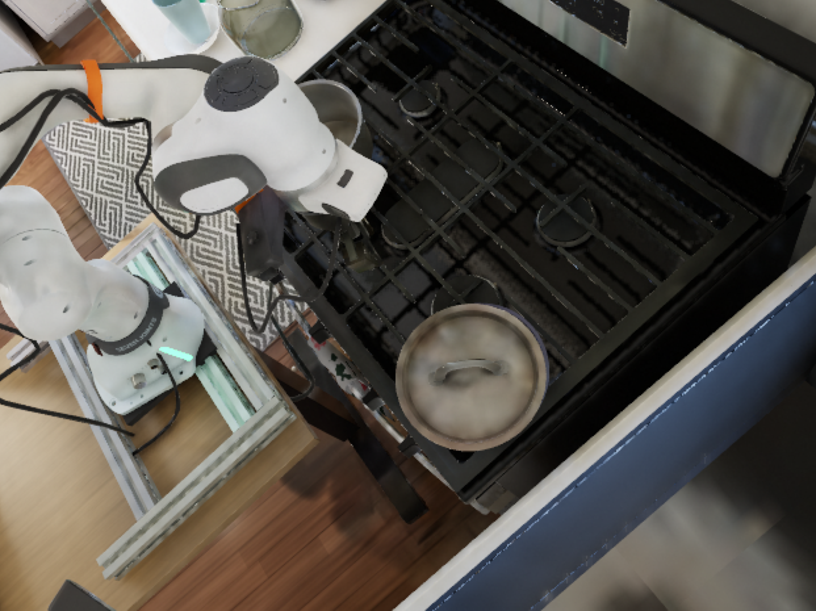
Give your best guess for how wide the beige pot lid is. (in m) Tell me briefly. Something like 0.192 m.
Figure out whether the beige pot lid or the glass coffee carafe is nearer the camera. Answer in a sentence. The beige pot lid is the nearer one.
